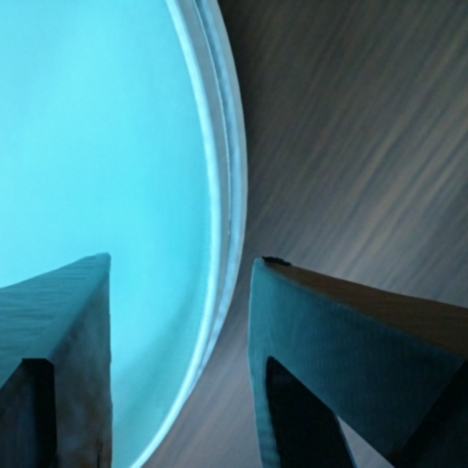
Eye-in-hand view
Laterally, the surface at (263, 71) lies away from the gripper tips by 0.018 m right.
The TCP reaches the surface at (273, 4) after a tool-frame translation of 0.019 m right, 0.029 m up and 0.060 m forward.
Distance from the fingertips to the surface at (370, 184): 0.064 m.
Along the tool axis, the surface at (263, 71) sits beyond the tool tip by 0.061 m.
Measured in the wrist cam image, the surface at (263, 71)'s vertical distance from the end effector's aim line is 0.016 m up.
